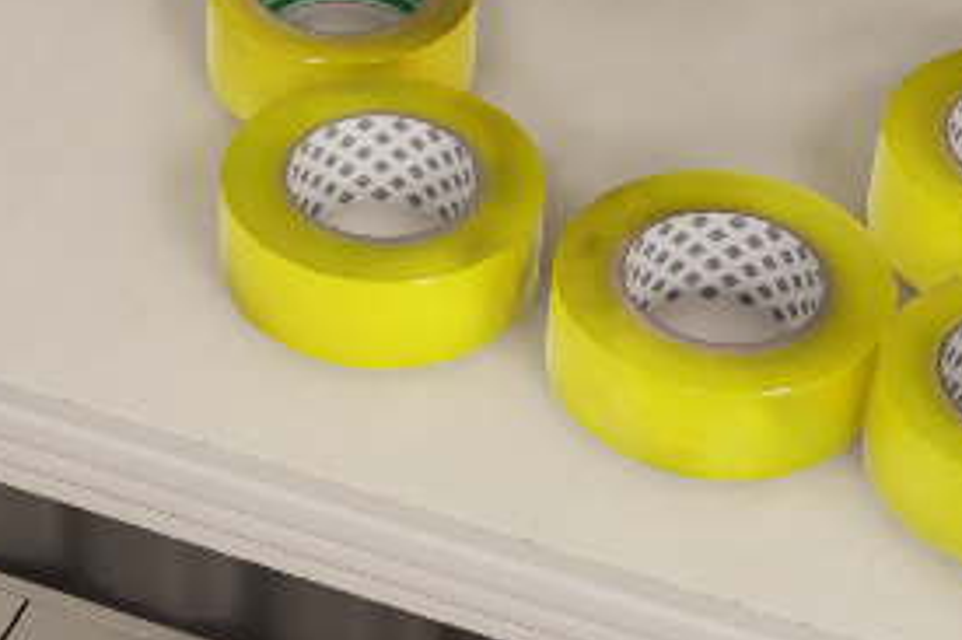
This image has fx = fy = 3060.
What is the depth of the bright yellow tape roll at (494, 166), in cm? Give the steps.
True size ≈ 12.9 cm
Opposite edges: (221, 223), (542, 223)
Size in the image = 542 - 221 = 321 px
Distance = focal length · true size / size in the image = 3060 · 12.9 / 321 = 123.0 cm
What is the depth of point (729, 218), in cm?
122.5
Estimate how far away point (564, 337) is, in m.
1.19
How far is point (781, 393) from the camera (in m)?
1.15
